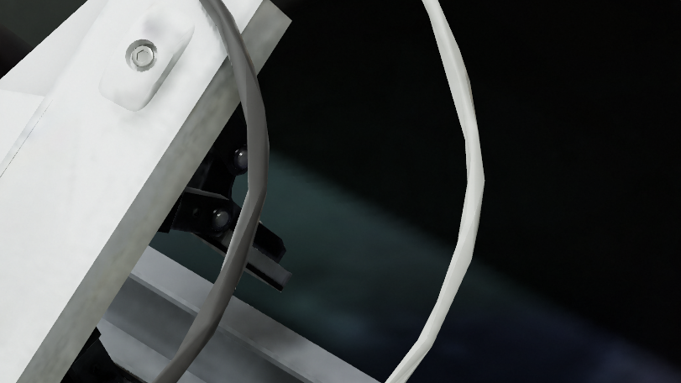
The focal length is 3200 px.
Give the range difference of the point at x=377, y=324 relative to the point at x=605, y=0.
-18 centimeters
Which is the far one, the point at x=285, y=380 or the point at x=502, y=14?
The point at x=502, y=14
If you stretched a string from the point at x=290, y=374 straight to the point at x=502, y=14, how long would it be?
25 centimeters
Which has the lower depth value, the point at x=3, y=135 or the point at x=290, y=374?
The point at x=3, y=135
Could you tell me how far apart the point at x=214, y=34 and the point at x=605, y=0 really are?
43 centimeters
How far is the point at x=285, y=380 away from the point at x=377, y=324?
4 centimeters
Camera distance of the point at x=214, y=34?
78 centimeters
